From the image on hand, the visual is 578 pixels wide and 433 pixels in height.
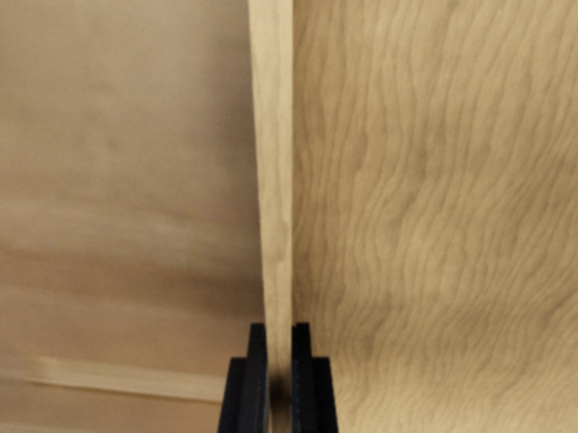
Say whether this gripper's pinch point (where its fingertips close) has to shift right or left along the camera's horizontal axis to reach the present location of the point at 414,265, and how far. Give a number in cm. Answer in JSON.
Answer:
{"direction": "right", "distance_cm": 5.5}

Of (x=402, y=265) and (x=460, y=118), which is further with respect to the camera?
(x=402, y=265)

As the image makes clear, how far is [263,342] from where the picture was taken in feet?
0.369

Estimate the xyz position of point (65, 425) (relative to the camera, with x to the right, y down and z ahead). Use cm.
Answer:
(-16.3, 15.2, 23.0)

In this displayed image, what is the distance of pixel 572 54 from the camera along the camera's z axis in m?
0.092

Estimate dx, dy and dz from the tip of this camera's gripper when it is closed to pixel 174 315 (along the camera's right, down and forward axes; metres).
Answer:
(-0.060, 0.002, 0.045)

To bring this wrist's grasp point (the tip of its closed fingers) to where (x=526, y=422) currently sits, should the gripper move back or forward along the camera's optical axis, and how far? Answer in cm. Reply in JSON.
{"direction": "forward", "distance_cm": 6.3}

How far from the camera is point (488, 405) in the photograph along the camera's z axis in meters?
0.183

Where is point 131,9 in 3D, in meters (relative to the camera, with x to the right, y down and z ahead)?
(-0.051, -0.067, 0.102)

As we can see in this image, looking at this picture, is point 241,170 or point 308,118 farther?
point 241,170

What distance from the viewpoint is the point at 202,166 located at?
12.9cm

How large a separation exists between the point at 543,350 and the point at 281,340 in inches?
5.68

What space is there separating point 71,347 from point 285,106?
0.664 feet

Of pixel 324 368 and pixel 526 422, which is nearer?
pixel 324 368

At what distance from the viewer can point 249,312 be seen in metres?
0.172

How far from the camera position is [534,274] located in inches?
5.24

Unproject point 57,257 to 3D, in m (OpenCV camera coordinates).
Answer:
(-0.113, 0.020, 0.153)

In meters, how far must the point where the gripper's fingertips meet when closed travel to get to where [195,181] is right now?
0.077

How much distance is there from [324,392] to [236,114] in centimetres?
10.2

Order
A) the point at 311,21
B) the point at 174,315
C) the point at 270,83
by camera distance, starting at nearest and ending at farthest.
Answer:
the point at 270,83, the point at 311,21, the point at 174,315

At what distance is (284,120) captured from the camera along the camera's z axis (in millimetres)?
67

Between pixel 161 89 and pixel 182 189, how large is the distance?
0.131ft

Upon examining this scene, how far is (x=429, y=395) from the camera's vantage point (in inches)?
6.97

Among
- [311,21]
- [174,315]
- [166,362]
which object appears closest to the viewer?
[311,21]

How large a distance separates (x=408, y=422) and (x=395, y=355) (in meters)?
0.066

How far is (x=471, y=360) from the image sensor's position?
0.162 metres

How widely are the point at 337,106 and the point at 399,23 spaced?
0.088 ft
